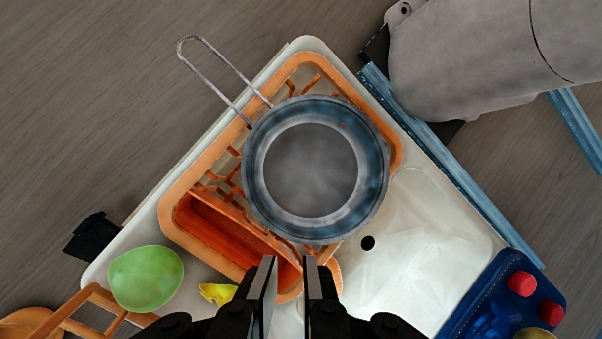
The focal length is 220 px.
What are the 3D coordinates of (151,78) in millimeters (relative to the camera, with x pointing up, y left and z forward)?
(95, 156, 236)

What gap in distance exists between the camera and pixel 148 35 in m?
0.231

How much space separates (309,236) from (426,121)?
0.781ft

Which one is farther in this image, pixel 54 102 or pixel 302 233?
pixel 54 102

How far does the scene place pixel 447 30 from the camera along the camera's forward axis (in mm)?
203

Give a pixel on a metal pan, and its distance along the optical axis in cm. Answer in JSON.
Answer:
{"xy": [330, 201], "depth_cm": 17.6}

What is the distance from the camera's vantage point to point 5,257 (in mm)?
226

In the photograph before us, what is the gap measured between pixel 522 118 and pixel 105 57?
559 millimetres

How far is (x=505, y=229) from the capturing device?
35.0cm

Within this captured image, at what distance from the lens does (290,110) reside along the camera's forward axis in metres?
0.158

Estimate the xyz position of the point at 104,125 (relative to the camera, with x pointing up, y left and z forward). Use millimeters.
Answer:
(45, 201, 232)

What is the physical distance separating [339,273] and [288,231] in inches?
4.43

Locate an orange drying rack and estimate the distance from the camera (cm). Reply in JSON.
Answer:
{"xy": [181, 207], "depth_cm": 15.9}

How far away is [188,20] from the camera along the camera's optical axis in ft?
0.779

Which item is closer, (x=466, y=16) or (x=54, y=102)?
(x=466, y=16)

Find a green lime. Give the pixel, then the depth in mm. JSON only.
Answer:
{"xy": [140, 274], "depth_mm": 121}

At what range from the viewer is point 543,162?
36.8 centimetres

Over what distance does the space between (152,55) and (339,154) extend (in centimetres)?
22.1

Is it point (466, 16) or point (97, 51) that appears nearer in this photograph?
point (466, 16)

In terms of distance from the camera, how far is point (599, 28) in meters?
0.124
